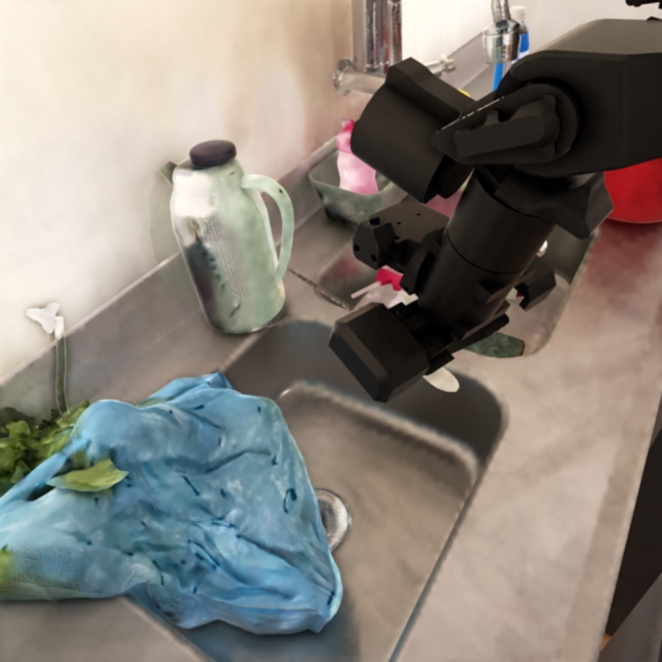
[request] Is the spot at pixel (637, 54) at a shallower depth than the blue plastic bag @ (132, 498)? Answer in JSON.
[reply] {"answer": true}
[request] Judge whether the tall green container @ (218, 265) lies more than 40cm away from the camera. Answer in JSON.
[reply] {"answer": true}
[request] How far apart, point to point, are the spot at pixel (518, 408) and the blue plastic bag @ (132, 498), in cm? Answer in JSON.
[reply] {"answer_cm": 41.0}
